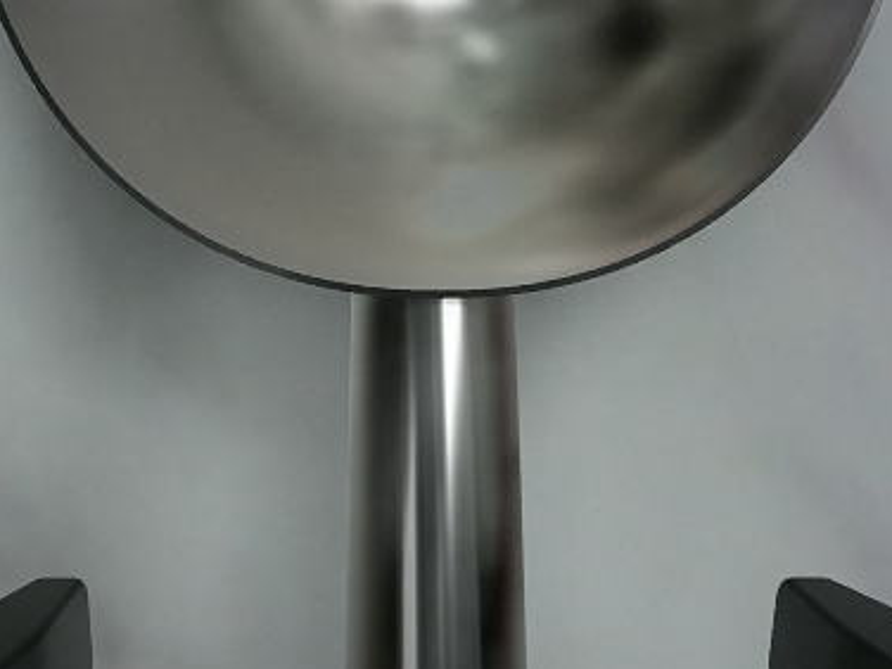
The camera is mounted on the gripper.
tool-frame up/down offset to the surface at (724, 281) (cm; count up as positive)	1.2
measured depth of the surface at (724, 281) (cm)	18.4
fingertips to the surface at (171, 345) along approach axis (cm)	7.1
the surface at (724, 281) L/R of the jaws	right
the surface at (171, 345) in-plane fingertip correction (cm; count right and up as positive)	-3.4, 0.5
